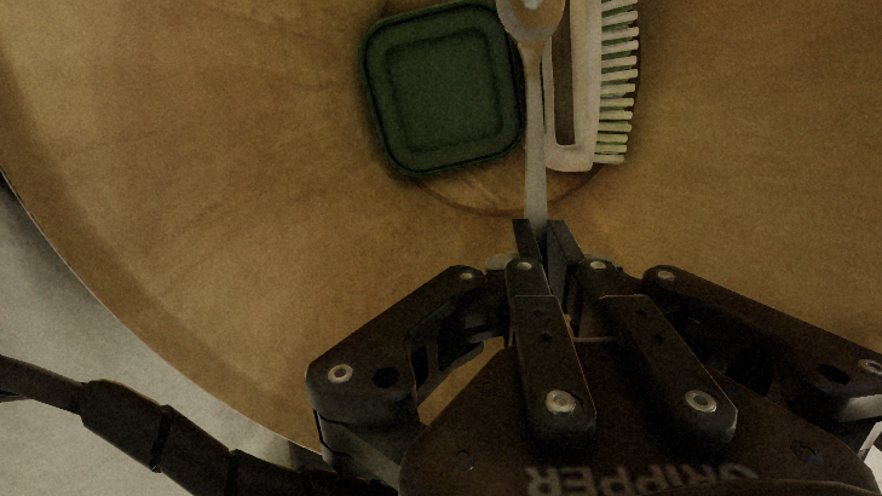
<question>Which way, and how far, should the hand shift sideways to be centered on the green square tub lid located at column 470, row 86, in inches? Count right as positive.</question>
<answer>-1.0</answer>
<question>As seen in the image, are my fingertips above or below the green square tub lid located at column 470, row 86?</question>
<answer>below</answer>
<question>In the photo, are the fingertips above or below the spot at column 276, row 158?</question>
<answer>below</answer>
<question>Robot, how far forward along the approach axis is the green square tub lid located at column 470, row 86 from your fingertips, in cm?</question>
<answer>9.7</answer>
